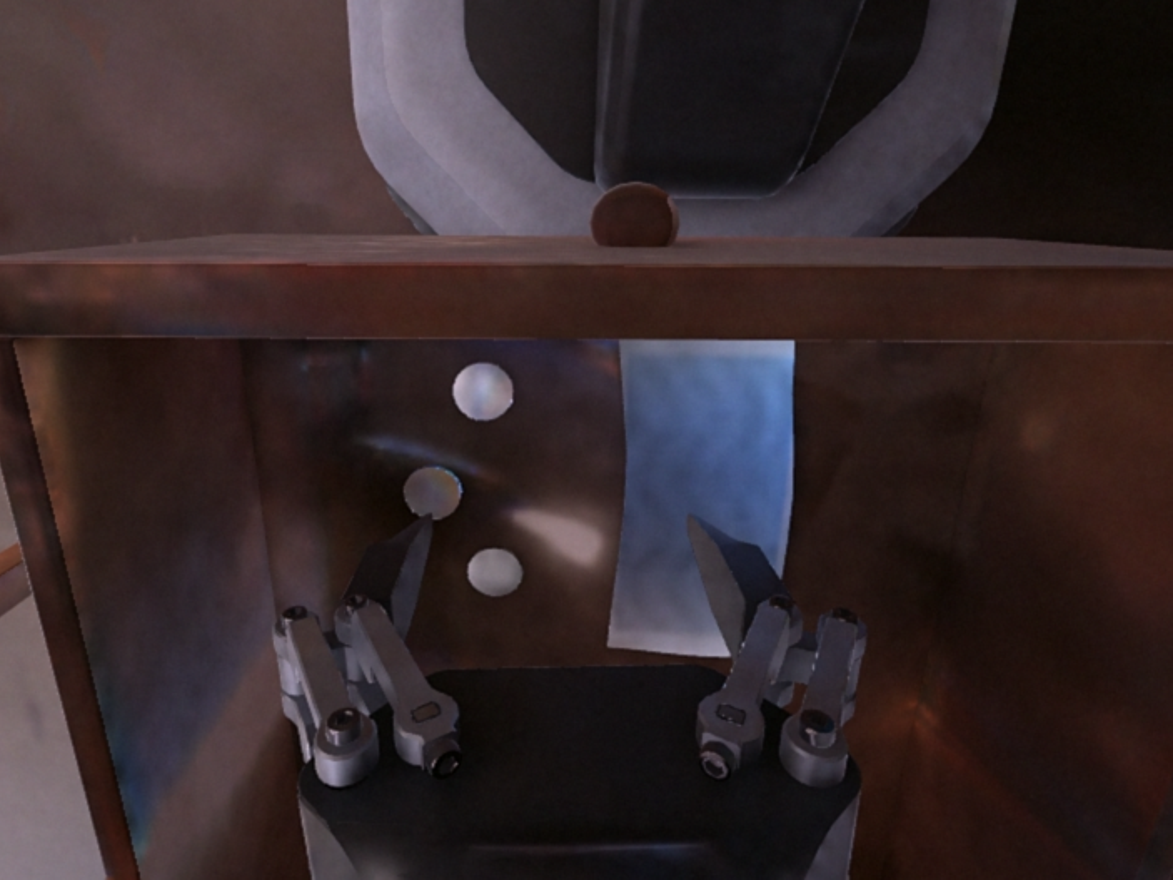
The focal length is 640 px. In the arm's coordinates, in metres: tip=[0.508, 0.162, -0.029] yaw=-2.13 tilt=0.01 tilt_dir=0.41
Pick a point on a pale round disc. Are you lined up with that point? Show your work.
Pale round disc: pixel (479, 401)
Spot straight below the gripper: (556, 450)
Gap right in the picture: about -0.032 m
Gap up in the picture: about 0.023 m
Picture right, in the arm's axes = (cos(yaw), sin(yaw)) = (cos(-2.13), sin(-2.13)) = (-0.531, -0.848)
Picture up, in the arm's axes = (-sin(yaw), cos(yaw)) = (0.848, -0.531)
Move = gap right * picture right + gap up * picture up = -0.032 * (-0.531, -0.848) + 0.023 * (0.848, -0.531) = (0.036, 0.015) m
Target = tip + move = (0.508, 0.162) + (0.036, 0.015) = (0.544, 0.177) m
Length of the move = sqrt(0.036^2 + 0.015^2) = 0.039 m
Lined up (within 0.02 m)? 0.039 >= 0.02, so no
